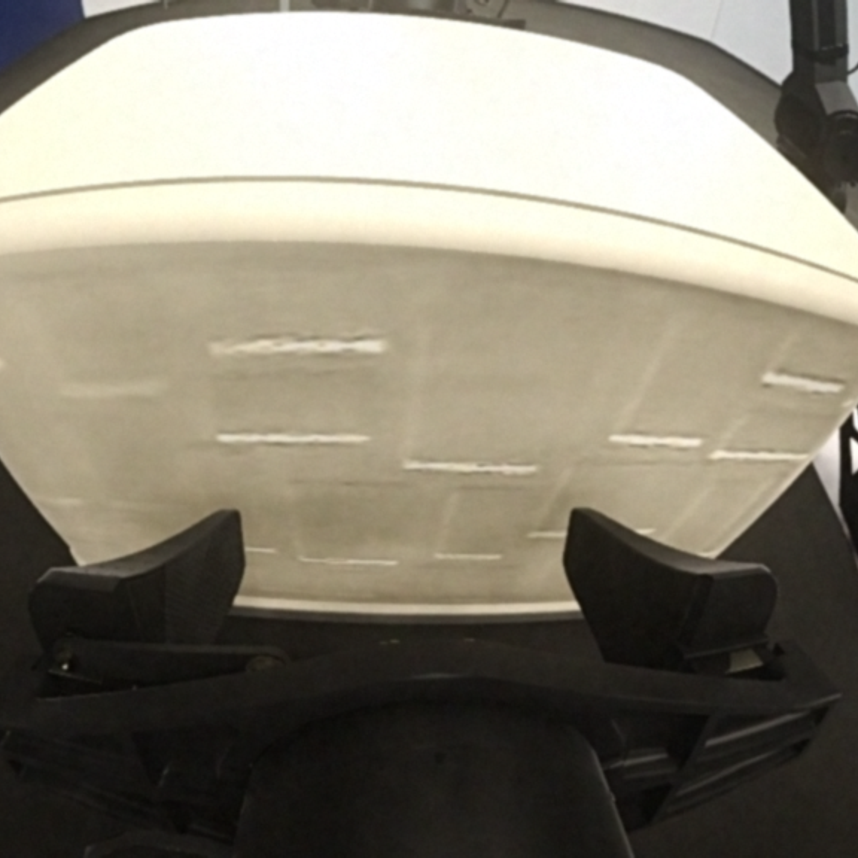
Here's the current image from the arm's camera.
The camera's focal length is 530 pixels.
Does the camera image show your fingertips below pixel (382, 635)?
No
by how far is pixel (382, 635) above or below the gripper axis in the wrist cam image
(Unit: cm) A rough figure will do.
9 down
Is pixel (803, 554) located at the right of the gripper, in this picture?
Yes
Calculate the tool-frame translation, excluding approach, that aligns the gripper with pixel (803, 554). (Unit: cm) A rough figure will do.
27 right, 8 down
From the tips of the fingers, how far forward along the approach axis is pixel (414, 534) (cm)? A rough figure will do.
2
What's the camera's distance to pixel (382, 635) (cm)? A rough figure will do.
24
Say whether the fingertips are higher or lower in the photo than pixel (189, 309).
Lower
